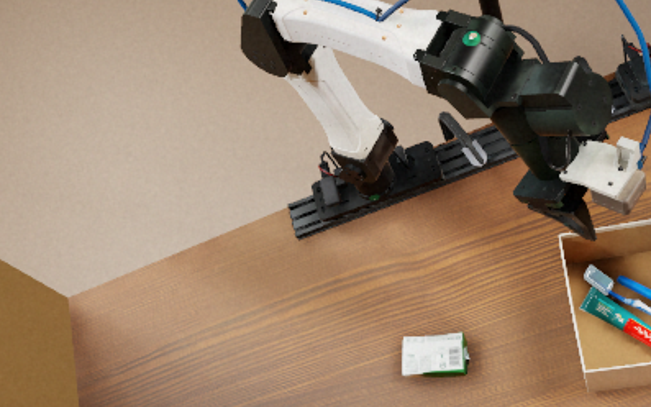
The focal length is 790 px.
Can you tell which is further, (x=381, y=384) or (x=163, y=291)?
(x=163, y=291)

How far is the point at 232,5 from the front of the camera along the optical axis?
2.604 meters

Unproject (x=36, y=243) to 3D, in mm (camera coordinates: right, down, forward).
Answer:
(-858, 120, 2411)

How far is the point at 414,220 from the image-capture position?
1211mm

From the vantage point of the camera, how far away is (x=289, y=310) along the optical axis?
1.210 m

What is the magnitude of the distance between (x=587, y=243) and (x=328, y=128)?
14.88 inches

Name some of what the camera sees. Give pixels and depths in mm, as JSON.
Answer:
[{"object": "open box", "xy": [609, 365], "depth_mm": 1022}]

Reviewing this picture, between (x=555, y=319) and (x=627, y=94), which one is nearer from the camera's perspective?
(x=555, y=319)

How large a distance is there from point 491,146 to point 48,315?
2.434 feet

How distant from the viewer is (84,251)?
7.679 ft

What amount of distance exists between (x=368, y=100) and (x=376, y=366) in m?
1.252

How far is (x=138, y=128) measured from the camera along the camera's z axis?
2.490 metres

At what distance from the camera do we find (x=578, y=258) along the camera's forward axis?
108.4 cm

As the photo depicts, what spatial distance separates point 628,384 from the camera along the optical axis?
0.992 meters

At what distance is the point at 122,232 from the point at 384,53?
1696 mm

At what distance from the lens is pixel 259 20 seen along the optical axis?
816mm

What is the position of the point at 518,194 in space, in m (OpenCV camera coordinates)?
(0.206, -0.010, 0.833)

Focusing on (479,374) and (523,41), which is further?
(523,41)
